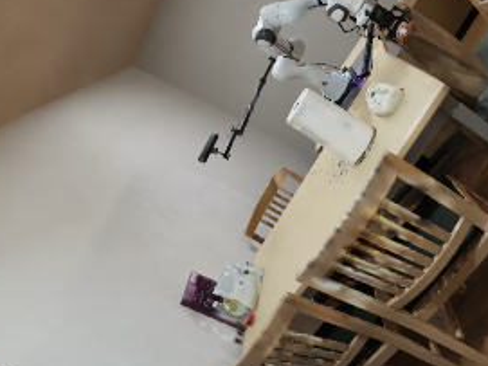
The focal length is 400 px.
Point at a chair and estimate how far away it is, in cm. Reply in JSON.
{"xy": [436, 217], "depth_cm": 131.0}
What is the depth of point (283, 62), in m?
2.013
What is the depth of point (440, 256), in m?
1.081
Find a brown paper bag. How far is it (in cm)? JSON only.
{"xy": [467, 69], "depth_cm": 132.5}
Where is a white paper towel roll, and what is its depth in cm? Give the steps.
Position in the image: (316, 116)
Opposite edges: (321, 145), (343, 108)
Apparent size = √((343 - 321)² + (145 - 108)²) = 43 px
Real size ≈ 15.4 cm
Distance = focal length · real size / apparent size = 400 · 15.4 / 43 = 143.3 cm
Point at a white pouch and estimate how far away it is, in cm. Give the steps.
Position in the image: (249, 289)
Opposite edges: (217, 281), (261, 297)
Apparent size = √((261 - 217)² + (297 - 281)²) = 47 px
Real size ≈ 20.7 cm
Distance = focal length · real size / apparent size = 400 · 20.7 / 47 = 176.2 cm
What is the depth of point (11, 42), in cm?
171.2
